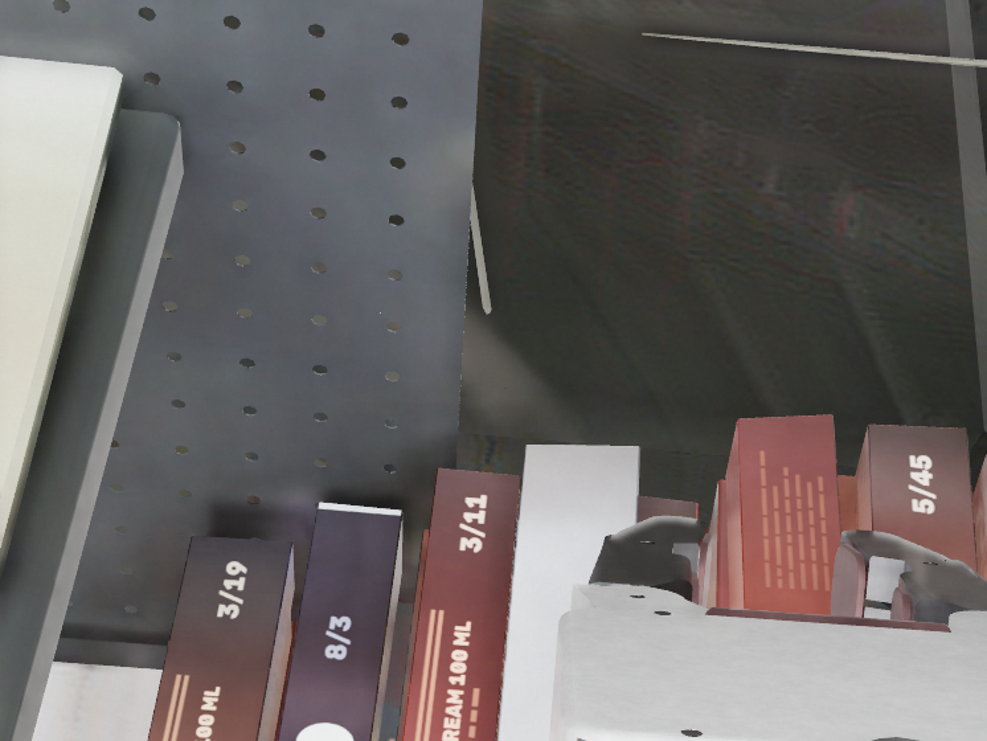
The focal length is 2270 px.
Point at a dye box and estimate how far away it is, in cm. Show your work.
Location: (474, 639)
Endpoints: (414, 645), (503, 654)
Apparent size = √((503 − 414)² + (654 − 645)²) = 89 px
True size ≈ 3.5 cm
Distance = focal length × true size ÷ apparent size = 2270 × 3.5 ÷ 89 = 89.3 cm
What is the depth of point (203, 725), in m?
0.909
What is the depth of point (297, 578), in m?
1.032
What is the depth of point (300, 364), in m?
0.925
